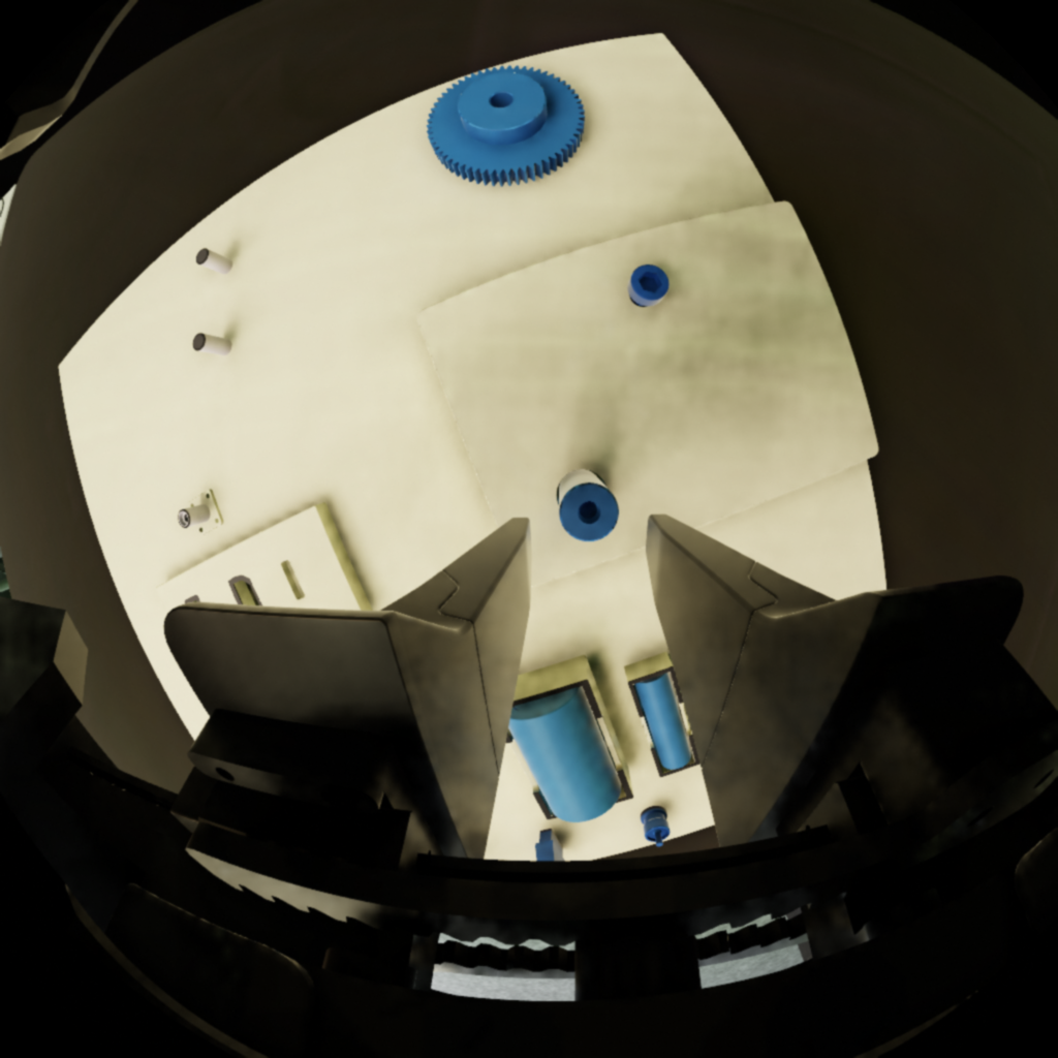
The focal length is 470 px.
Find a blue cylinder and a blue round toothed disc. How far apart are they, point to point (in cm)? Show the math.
Blue cylinder: at (584, 501), depth ≈ 12.0 cm
Blue round toothed disc: at (529, 122), depth ≈ 12.3 cm
Offset in the image plane ≈ 14.0 cm
Depth offset = 12.3 - 12.0 = 0.3 cm
Straight-line distance = sqrt(offset in the image plane^2 + depth offset^2) = sqrt(14.0^2 + 0.3^2) = 14.0 cm
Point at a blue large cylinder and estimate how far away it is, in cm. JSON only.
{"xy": [565, 741], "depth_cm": 15.6}
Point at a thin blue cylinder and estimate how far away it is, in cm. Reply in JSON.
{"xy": [677, 745], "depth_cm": 17.4}
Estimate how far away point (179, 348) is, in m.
0.167
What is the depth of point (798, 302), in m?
0.137
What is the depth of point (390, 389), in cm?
16.6
